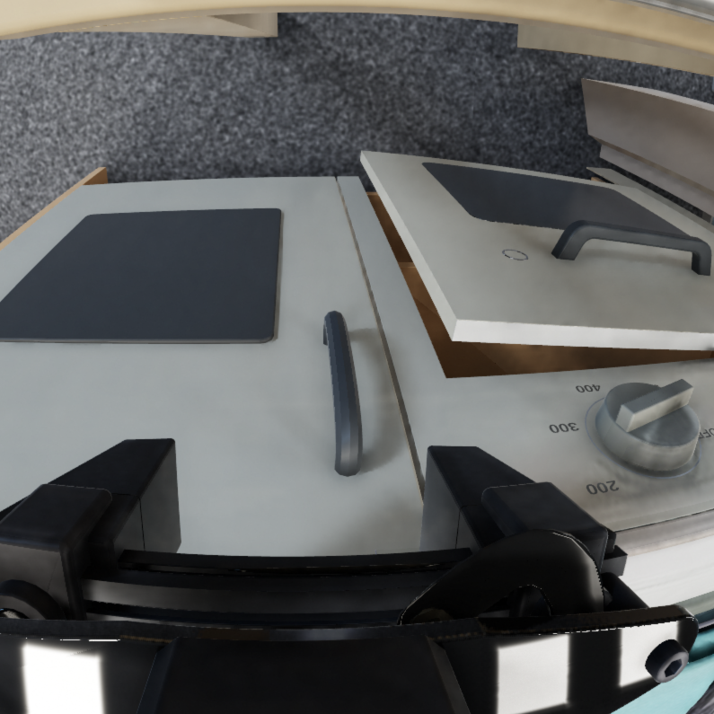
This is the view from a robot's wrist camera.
* **depth at the oven door seen at (491, 277):** 25.6 cm.
* **the stove knob seen at (654, 431) range from camera:** 18.5 cm.
* **camera range to point (442, 256):** 27.2 cm.
